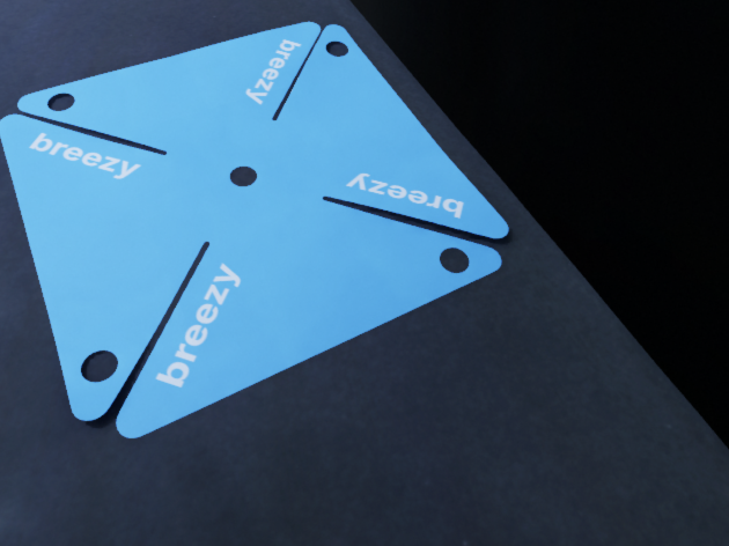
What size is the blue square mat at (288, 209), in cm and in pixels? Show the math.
True size ≈ 21.1 cm
Edge pixels: (38, 277), (455, 165)
Size in the image = √((455 − 38)² + (277 − 165)²) = 432 px
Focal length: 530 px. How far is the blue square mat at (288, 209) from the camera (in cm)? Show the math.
Depth = focal length × true size / size in the image = 530 × 21.1 / 432 = 25.9 cm
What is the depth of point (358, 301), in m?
0.239
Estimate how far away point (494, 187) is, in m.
0.279
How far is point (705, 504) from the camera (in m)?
0.202
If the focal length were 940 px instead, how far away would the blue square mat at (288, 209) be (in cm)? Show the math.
Depth = focal length × true size / size in the image = 940 × 21.1 / 432 = 45.9 cm
